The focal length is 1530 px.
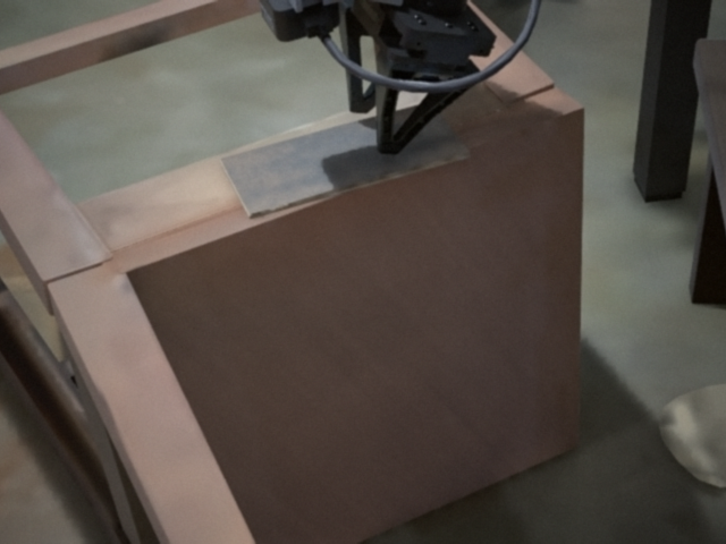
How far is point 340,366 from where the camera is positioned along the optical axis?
42.50 inches

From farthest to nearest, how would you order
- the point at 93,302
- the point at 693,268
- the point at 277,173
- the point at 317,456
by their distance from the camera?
the point at 693,268
the point at 317,456
the point at 277,173
the point at 93,302

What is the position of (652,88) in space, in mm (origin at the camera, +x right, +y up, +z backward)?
(274, 173, -1453)

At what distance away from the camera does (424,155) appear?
3.294 feet

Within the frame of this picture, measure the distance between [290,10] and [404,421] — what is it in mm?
360

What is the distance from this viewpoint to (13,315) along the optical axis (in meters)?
1.384

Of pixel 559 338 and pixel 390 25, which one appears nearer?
pixel 390 25

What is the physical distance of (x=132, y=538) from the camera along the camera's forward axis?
116.5 cm

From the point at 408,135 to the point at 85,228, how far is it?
0.216 metres

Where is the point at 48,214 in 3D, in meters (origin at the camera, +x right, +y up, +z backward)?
(-0.202, 0.037, -0.979)

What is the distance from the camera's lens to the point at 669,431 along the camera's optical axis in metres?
1.280

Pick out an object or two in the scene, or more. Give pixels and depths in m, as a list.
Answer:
- grey rectangular sheet (317, 156): 1.008 m

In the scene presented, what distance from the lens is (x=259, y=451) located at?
1.092 m

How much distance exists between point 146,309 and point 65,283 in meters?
0.058

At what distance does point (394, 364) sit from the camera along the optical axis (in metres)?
1.105

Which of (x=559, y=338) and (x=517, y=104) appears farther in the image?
(x=559, y=338)

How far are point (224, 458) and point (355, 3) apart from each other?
334mm

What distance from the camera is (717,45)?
1.268m
